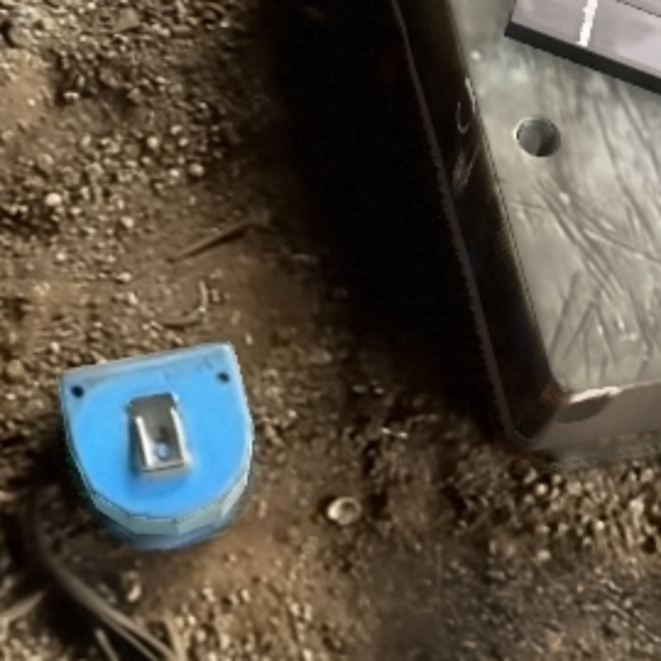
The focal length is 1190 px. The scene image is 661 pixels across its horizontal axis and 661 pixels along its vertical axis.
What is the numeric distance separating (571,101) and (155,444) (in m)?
0.188

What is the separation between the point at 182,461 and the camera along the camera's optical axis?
398 millimetres

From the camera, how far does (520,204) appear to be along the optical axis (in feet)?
1.340

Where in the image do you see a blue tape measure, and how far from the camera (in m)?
[157,466], 0.397 m

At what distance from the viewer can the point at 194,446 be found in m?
0.404

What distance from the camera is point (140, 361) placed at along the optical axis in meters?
0.415

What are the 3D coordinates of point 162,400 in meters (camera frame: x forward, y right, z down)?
(0.407, -0.057, 0.024)

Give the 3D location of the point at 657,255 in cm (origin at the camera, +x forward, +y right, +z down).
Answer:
(40.8, 11.2, -2.5)

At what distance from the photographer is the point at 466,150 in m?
0.440

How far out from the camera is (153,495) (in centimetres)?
39.6

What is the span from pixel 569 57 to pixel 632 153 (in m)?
0.041

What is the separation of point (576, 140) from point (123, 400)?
180mm

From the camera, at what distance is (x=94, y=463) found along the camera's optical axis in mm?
399

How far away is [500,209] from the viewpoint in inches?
16.15
